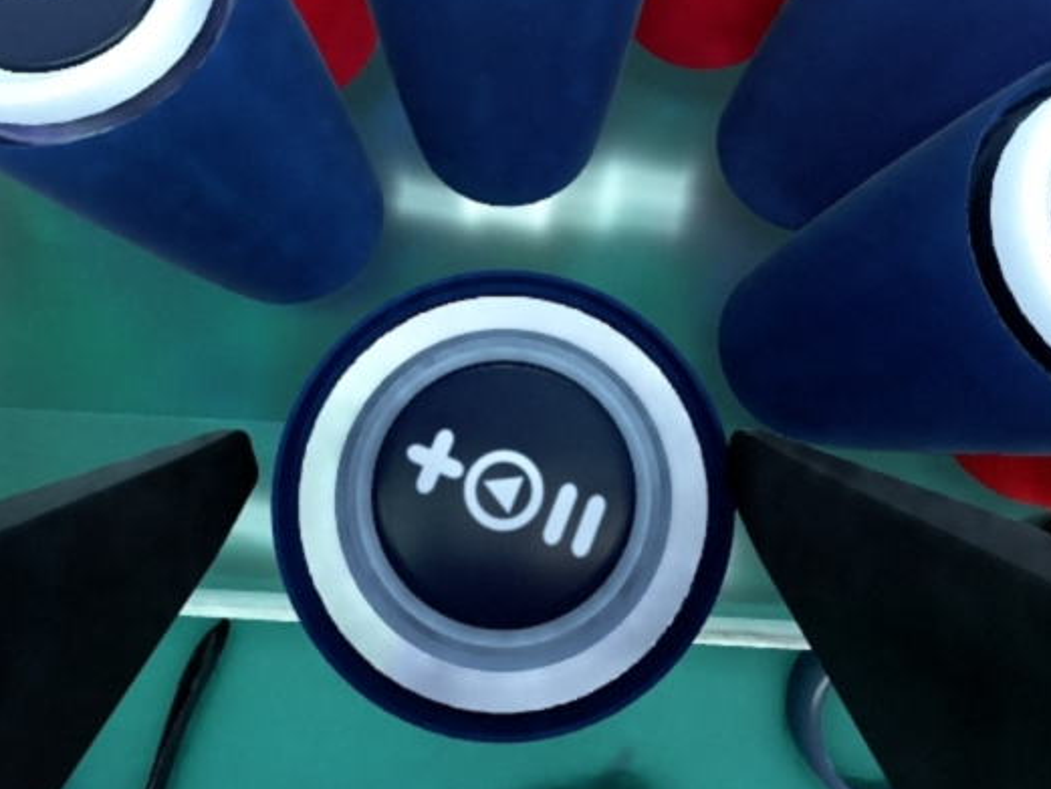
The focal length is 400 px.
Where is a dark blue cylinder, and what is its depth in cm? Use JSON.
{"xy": [503, 438], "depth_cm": 7.3}
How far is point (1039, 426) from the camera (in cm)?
8.2
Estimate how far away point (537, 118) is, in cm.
12.8
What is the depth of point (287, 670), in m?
0.18
